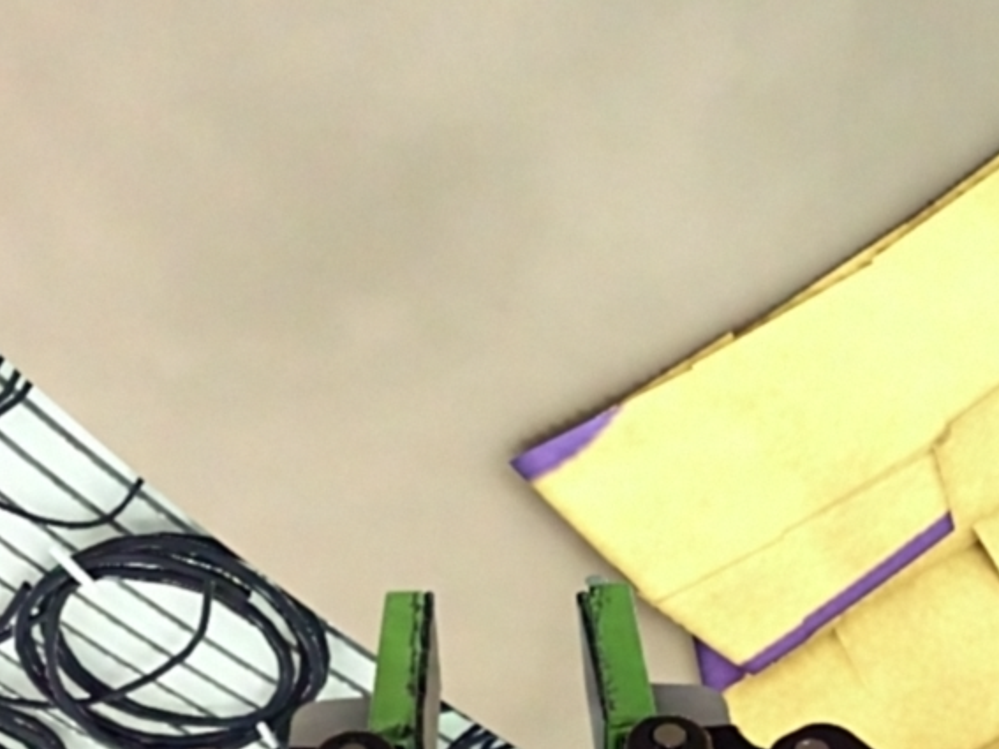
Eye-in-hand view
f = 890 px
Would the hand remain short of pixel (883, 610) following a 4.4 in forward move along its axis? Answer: Yes
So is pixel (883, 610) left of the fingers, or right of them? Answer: Right
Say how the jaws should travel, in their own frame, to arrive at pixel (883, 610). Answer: Right: 6.2 in, down: 4.9 in, forward: 6.3 in
